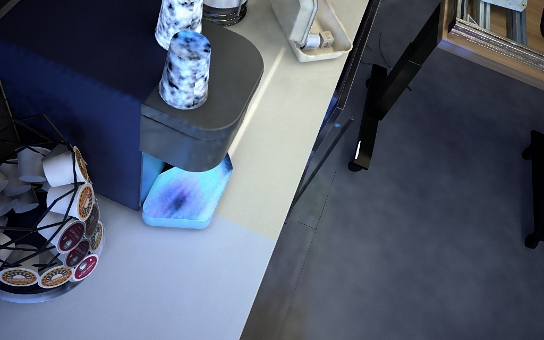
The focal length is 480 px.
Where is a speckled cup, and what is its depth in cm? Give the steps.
Location: (186, 62)
Edge pixels: (182, 109), (187, 30)
Apparent size = sqrt((187 - 182)**2 + (109 - 30)**2) = 79 px
Real size ~ 10.0 cm
Depth = focal length * real size / apparent size = 480 * 10.0 / 79 = 60.8 cm
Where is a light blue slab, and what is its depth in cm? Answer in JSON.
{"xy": [155, 223], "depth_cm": 85.7}
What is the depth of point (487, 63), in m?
1.453
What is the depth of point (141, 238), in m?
0.854
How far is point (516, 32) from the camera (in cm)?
148.4
